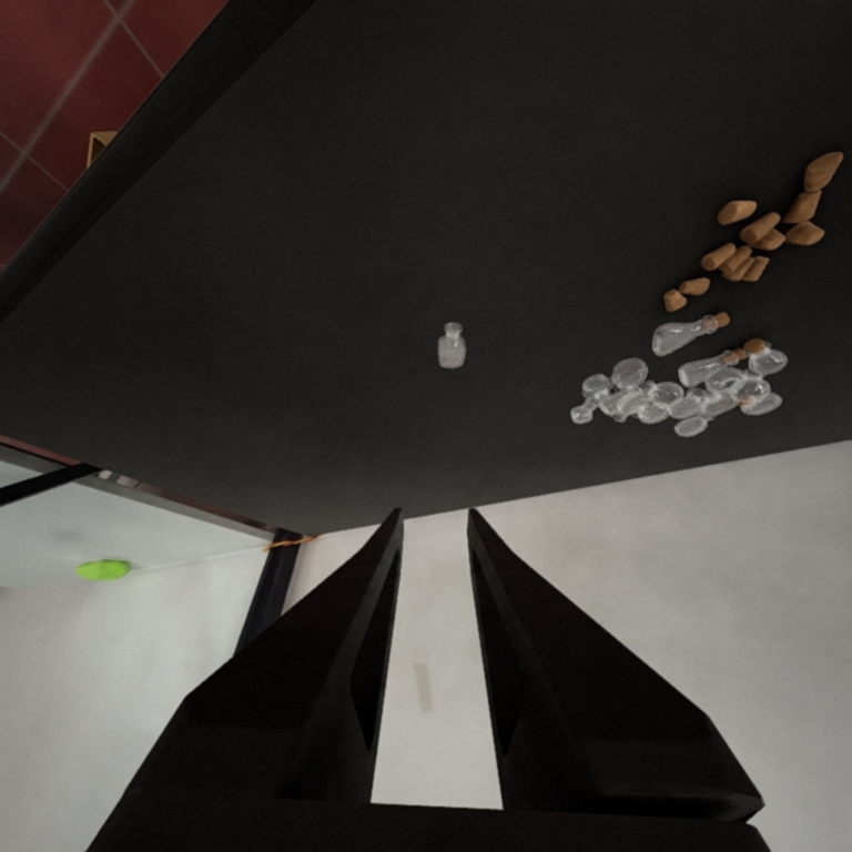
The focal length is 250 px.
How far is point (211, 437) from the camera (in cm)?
22.9
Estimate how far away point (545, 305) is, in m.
0.141
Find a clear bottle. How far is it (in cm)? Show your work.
Location: (456, 348)
Endpoints: (452, 323), (452, 367)
Size in pixels = 367 - 323 = 44 px
Actual size ≈ 2.5 cm
Depth = focal length * actual size / size in pixels = 250 * 2.5 / 44 = 14.2 cm
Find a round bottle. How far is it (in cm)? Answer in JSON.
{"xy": [659, 395], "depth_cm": 17.9}
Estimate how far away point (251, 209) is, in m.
0.107
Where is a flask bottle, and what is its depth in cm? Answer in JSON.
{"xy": [689, 331], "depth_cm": 14.4}
